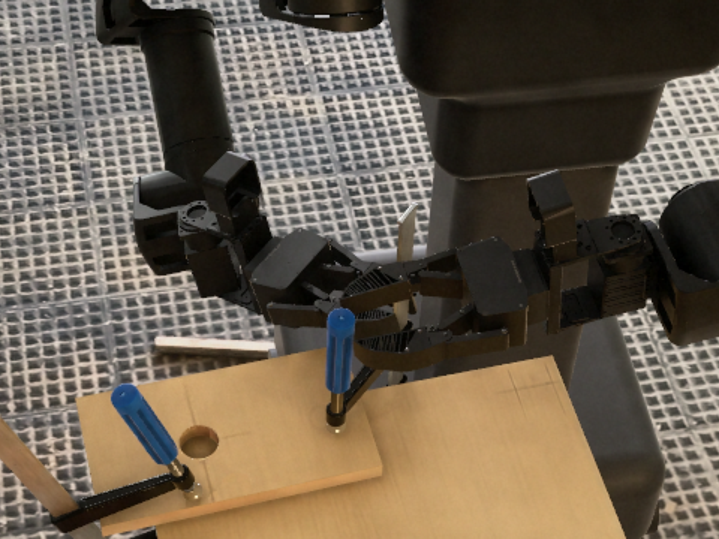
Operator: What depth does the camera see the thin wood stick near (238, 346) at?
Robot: 2.68 m
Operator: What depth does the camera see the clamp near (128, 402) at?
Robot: 1.40 m
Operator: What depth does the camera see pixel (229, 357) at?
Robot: 2.69 m
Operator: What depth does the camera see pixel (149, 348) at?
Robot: 2.69 m
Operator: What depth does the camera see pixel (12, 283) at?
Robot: 2.77 m
